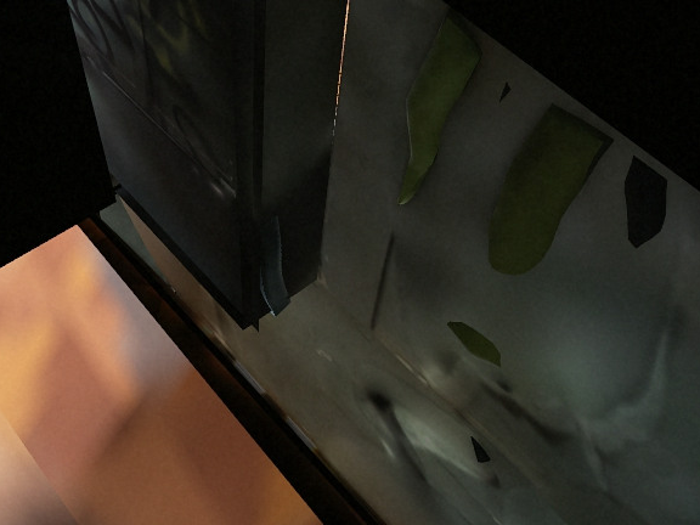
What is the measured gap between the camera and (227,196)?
1117 millimetres

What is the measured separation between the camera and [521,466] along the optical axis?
1212 mm

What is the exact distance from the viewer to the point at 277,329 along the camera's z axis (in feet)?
5.374

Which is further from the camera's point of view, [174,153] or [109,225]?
[109,225]

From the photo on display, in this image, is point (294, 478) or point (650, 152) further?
point (294, 478)

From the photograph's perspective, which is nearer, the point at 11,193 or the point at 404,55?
the point at 404,55

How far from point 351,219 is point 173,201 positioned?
307 mm

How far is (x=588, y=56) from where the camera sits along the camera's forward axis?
2.242 ft

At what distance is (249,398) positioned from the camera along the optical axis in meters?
1.937

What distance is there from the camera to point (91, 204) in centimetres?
143.6

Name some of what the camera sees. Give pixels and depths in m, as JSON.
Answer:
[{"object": "olive green strip", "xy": [515, 246], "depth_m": 0.918}]

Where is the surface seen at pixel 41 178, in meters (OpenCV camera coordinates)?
(-0.490, -0.134, 1.303)

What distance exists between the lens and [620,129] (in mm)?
699

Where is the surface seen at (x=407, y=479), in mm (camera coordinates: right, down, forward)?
(108, 405, 1548)

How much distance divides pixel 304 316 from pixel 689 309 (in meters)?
0.835

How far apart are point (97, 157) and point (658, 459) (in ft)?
3.145

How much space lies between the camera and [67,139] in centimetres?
128.2

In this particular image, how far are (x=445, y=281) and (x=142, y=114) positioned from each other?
501mm
